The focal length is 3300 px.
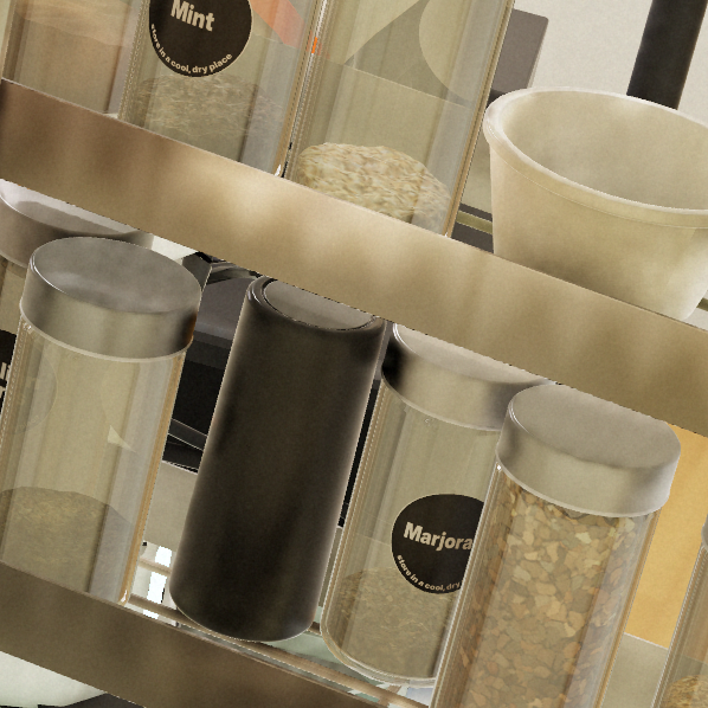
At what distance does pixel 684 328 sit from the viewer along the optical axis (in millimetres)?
758

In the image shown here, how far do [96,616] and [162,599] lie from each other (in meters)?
0.979

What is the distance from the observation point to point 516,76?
8.572 feet

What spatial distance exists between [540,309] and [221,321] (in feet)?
3.727

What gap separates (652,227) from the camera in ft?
2.522

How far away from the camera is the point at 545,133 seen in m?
0.820

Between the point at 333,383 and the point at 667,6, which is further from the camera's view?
the point at 667,6

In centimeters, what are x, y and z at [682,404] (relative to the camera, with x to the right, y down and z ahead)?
(7.6, 1.2, 76.5)

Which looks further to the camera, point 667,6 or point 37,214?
point 667,6

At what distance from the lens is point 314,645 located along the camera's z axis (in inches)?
76.14

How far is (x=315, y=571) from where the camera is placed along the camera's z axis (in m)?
0.869

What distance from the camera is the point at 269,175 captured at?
78.1 centimetres

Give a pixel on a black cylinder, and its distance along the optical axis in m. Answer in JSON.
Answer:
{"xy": [246, 513], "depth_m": 0.854}

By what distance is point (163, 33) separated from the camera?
786 millimetres

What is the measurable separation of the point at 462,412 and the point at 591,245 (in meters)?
0.073

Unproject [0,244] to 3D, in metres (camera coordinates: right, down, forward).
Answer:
(-0.092, -0.028, 0.860)

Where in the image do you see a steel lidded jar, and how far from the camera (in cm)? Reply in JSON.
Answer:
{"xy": [103, 322], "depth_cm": 81.4}

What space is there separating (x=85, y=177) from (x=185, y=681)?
134mm
